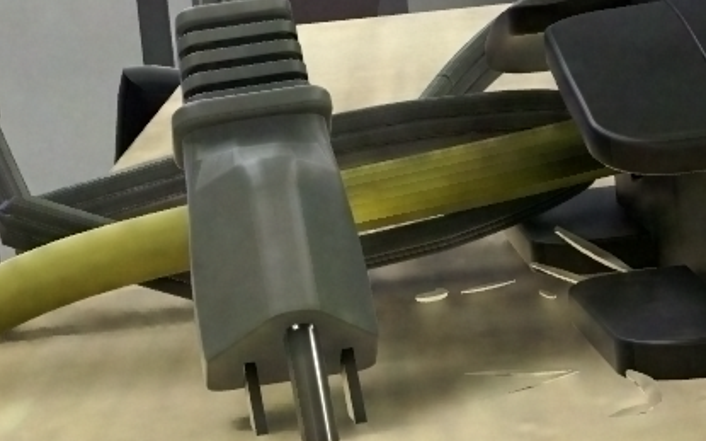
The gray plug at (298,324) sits 44.7 cm from the camera.
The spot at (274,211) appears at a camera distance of 44.9 cm.
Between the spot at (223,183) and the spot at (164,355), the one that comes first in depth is the spot at (223,183).
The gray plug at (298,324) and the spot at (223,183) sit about 2.3 cm from each other.
